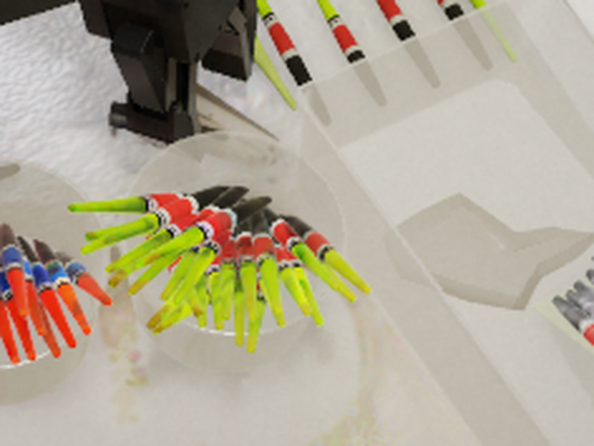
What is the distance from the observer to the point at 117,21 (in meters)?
0.586

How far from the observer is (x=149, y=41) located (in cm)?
58.1

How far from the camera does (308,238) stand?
0.622 metres

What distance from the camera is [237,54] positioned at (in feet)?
2.223

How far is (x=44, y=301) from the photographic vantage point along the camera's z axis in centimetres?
59.3

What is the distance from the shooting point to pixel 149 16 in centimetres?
57.2

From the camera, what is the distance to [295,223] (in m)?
0.646

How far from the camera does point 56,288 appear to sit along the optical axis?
23.61 inches
